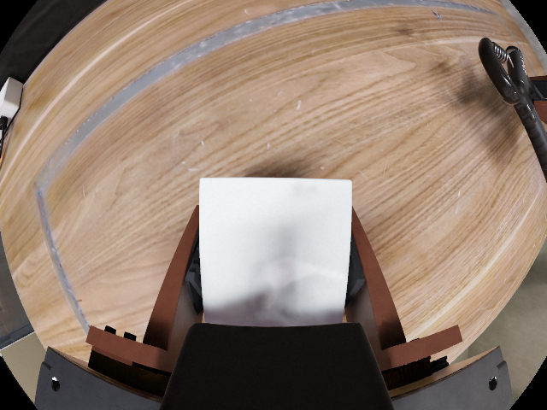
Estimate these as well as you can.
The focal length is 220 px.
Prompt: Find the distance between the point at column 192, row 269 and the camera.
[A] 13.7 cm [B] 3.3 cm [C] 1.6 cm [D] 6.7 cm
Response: D

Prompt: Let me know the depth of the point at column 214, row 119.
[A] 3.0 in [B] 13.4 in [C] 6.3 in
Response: C

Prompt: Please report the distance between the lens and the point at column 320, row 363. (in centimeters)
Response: 1.8 cm.

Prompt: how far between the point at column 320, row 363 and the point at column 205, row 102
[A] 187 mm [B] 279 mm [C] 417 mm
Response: A

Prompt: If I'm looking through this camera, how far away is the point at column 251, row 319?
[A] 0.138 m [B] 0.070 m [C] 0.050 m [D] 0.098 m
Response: B

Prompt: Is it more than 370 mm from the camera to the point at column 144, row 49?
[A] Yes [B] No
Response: B

